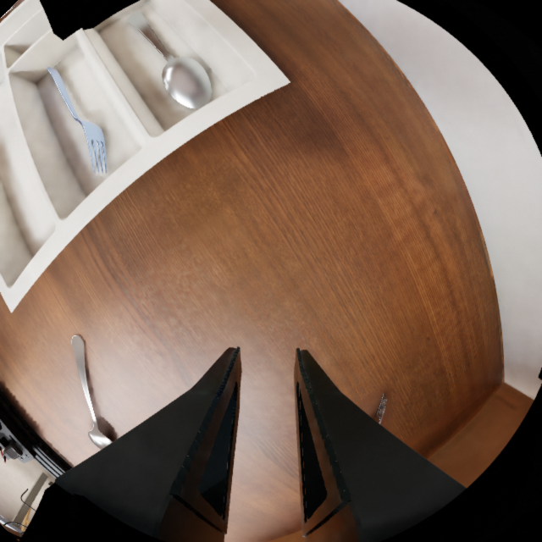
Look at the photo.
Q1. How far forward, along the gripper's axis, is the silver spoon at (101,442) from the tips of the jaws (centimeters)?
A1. 3.6

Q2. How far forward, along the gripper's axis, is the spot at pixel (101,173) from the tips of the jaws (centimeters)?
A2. 14.5

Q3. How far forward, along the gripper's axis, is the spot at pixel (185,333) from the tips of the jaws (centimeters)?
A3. 11.4

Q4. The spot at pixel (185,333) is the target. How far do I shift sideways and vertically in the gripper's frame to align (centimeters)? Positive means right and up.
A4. -8.3, -8.0

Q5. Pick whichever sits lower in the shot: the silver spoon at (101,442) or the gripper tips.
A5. the silver spoon at (101,442)

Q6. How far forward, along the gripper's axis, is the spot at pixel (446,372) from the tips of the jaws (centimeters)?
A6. 13.4

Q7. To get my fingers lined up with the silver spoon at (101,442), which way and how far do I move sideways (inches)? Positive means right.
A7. -8.5

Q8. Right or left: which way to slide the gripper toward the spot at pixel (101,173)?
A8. left

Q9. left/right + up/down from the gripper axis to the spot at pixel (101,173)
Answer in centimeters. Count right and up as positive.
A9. -16.5, 7.8

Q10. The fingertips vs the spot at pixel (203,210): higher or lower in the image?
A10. lower

